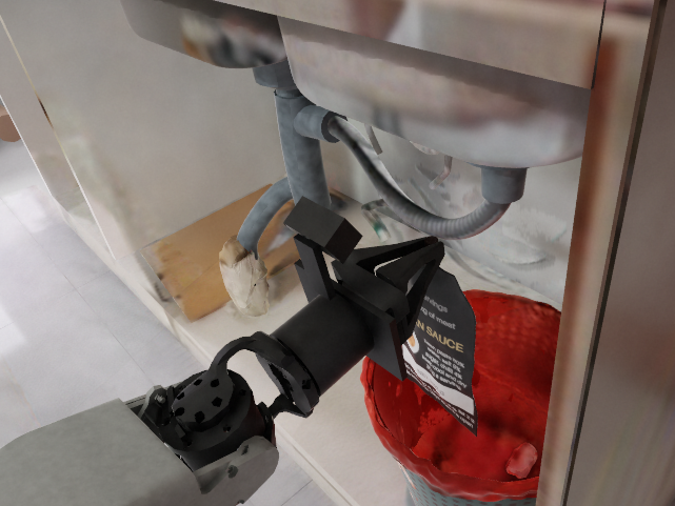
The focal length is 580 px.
Query: Checking: how far is the point at <67, 446> from my camera right now? Answer in cm. A rough figure will do. Return JSON.
Result: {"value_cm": 32}
Query: What's the distance from my viewpoint to the point at <334, 138>? Answer in cm. A rough figure will do. Return JSON.
Result: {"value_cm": 81}
Query: Are the camera and the point at <581, 427> less than 40 centimeters apart? Return JSON.
Result: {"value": true}
Query: From this vantage point, how far off is the point at <575, 502>? Answer in cm. A rough figure will do. Return JSON.
Result: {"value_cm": 40}
Query: The point at <445, 19> and the point at <197, 43>: how much farther off is the second one? Answer in cm. A rough figure will do. Return JSON.
Result: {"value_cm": 38}
Query: Tell me the distance from the camera to the point at <187, 9>. Answer in cm. A rough figure will do. Return JSON.
Result: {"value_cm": 61}
Query: I need the actual distance from the point at <187, 9> to the point at <445, 19>, not the on-screen one. Answer in cm. A rough figure will do. Return JSON.
Result: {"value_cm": 43}
